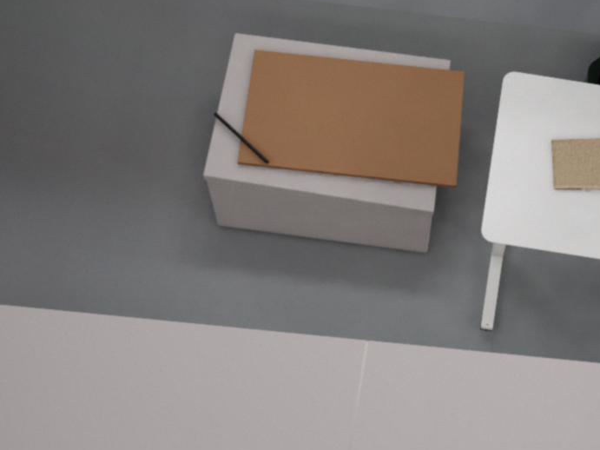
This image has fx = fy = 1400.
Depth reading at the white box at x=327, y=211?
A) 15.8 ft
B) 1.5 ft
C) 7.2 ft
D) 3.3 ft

A

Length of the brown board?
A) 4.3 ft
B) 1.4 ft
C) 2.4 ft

C

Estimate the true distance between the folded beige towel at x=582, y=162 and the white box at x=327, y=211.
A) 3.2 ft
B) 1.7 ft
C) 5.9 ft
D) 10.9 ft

A

